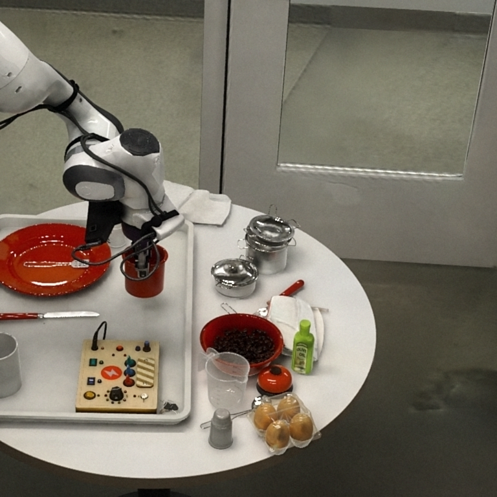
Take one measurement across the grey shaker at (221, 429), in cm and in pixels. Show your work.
Actual size: about 4.1 cm
Edge pixels: (209, 429), (232, 429)
Size in pixels = 232 - 209 = 23 px
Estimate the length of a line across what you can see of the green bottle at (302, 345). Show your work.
Actual size: about 4.0 cm
Edge pixels: (293, 345), (313, 347)
Size in pixels = sqrt((313 - 293)^2 + (347 - 345)^2) = 20 px
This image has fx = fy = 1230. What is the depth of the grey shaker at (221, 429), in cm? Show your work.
Depth = focal length * actual size / size in pixels = 1230 * 4.1 / 23 = 219.3 cm
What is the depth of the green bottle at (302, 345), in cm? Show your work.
Depth = focal length * actual size / size in pixels = 1230 * 4.0 / 20 = 246.0 cm
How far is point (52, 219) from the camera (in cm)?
273.8
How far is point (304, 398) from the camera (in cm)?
234.5
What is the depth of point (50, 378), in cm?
234.4
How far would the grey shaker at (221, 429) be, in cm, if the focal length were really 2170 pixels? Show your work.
Depth = focal length * actual size / size in pixels = 2170 * 4.1 / 23 = 386.8 cm
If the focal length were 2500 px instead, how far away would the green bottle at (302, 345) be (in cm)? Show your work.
Depth = focal length * actual size / size in pixels = 2500 * 4.0 / 20 = 500.0 cm
